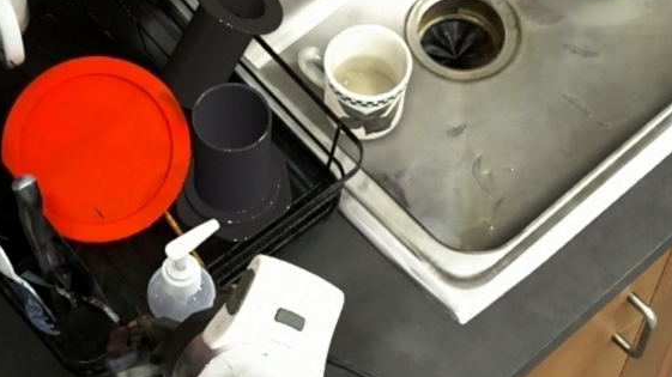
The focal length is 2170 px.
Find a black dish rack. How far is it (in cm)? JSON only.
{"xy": [238, 256], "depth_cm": 173.4}
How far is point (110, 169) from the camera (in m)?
1.820
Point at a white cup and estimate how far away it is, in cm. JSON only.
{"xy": [359, 86], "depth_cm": 208.8}
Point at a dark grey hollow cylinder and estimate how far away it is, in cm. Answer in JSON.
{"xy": [243, 201], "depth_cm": 180.0}
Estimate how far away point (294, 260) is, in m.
1.874
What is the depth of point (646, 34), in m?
2.147
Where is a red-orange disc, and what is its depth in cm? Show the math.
Pixel: (117, 159)
Edge pixels: (43, 72), (158, 217)
Size in pixels = sqrt((158 - 43)**2 + (217 - 72)**2) = 185 px
True size ~ 15.5 cm
Depth = focal length * true size / size in pixels = 2170 * 15.5 / 185 = 181.8 cm
